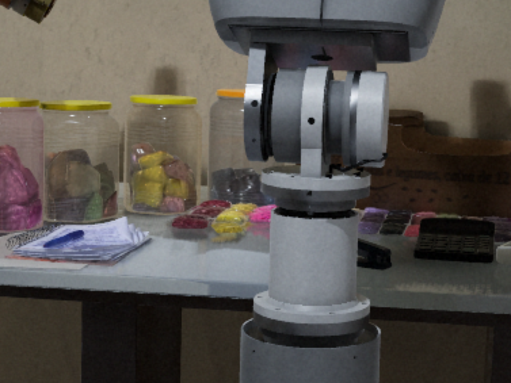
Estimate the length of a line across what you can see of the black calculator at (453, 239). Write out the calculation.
True size ≈ 11.8 cm
Endpoints: (417, 237), (494, 242)
Size in pixels = sqrt((494 - 417)^2 + (242 - 237)^2) = 77 px
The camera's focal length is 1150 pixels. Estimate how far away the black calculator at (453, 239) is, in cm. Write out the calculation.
Depth = focal length * true size / size in pixels = 1150 * 11.8 / 77 = 176.2 cm
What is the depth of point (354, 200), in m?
1.304
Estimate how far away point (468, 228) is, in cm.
180.8
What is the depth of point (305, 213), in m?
1.286
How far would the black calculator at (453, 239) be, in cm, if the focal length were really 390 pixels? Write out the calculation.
Depth = focal length * true size / size in pixels = 390 * 11.8 / 77 = 59.8 cm
